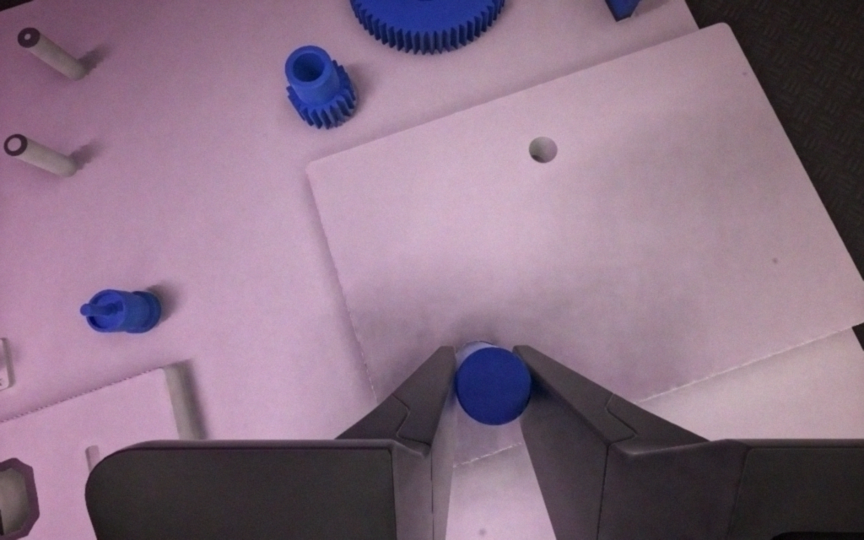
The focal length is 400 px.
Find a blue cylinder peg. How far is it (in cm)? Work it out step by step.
Pixel: (485, 384)
Opposite edges: (493, 345), (493, 425)
Apparent size = 425 - 345 = 80 px
True size ≈ 1.6 cm
Distance = focal length × true size / apparent size = 400 × 1.6 / 80 = 8.0 cm
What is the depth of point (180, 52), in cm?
15.6
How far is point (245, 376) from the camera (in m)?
0.136
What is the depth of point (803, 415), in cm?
12.8
